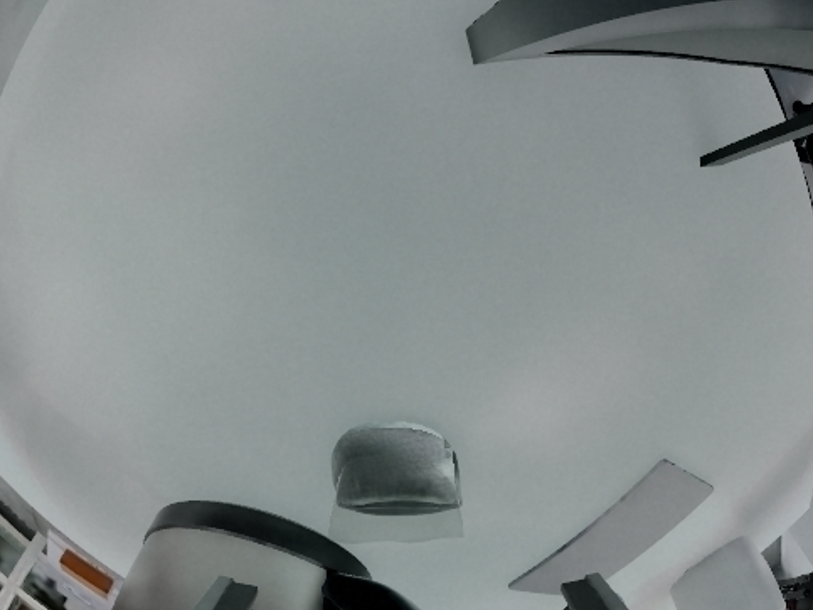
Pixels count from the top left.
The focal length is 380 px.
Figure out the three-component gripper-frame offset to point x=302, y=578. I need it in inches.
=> left by 2.0 inches, then down by 2.0 inches, then forward by 2.1 inches
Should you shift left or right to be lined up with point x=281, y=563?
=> left
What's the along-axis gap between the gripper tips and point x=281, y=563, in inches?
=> 2.2 inches
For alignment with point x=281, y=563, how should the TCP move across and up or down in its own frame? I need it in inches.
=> left by 2.4 inches, then down by 1.7 inches
